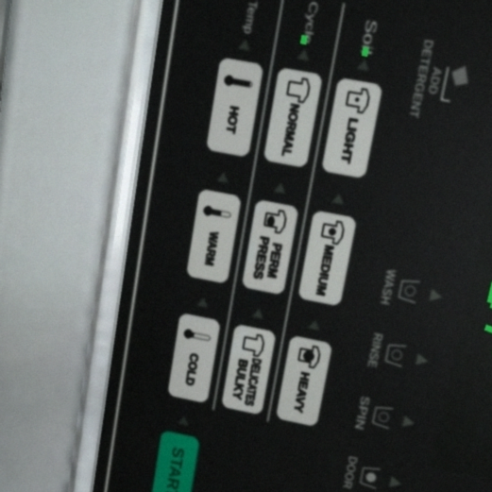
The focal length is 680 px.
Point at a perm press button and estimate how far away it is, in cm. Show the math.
Position in the image: (274, 232)
Edges: (262, 289), (277, 203)
Apparent size = sqrt((277 - 262)^2 + (289 - 203)^2) = 87 px
True size: about 2.3 cm
Depth = focal length * true size / apparent size = 680 * 2.3 / 87 = 18.0 cm
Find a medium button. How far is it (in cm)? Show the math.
Position in the image: (321, 257)
Edges: (319, 302), (335, 214)
Apparent size = sqrt((335 - 319)^2 + (302 - 214)^2) = 89 px
True size: about 2.4 cm
Depth = focal length * true size / apparent size = 680 * 2.4 / 89 = 18.3 cm
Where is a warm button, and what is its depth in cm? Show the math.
Position in the image: (215, 251)
Edges: (206, 279), (220, 192)
Apparent size = sqrt((220 - 206)^2 + (279 - 192)^2) = 88 px
True size: about 2.4 cm
Depth = focal length * true size / apparent size = 680 * 2.4 / 88 = 18.5 cm
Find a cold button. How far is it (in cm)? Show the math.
Position in the image: (190, 354)
Edges: (187, 398), (200, 317)
Apparent size = sqrt((200 - 187)^2 + (398 - 317)^2) = 82 px
True size: about 2.3 cm
Depth = focal length * true size / apparent size = 680 * 2.3 / 82 = 19.1 cm
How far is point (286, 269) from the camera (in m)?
0.18
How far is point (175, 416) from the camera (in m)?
0.19
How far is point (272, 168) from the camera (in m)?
0.18
